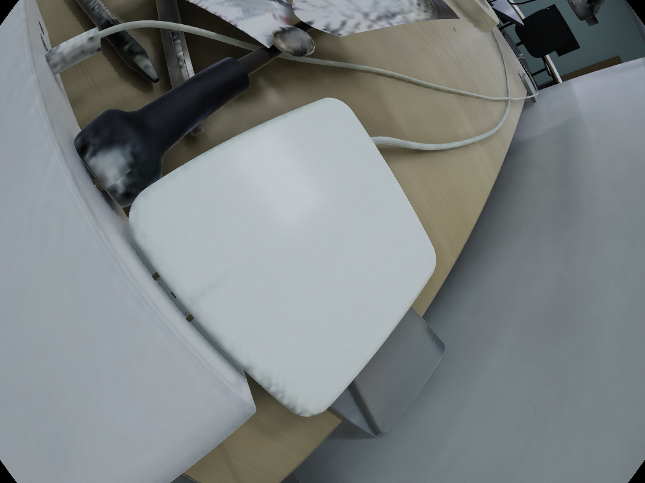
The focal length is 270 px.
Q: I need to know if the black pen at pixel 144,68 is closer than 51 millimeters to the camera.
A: no
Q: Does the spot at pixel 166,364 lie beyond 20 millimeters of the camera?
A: yes
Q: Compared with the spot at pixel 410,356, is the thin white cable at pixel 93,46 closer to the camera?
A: yes
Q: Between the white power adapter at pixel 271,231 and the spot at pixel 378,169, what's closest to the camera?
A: the white power adapter at pixel 271,231
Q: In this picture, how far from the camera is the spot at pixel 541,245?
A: 137 millimeters
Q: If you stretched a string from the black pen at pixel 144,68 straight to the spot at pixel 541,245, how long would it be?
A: 236 millimeters
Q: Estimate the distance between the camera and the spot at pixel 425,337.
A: 125 millimeters
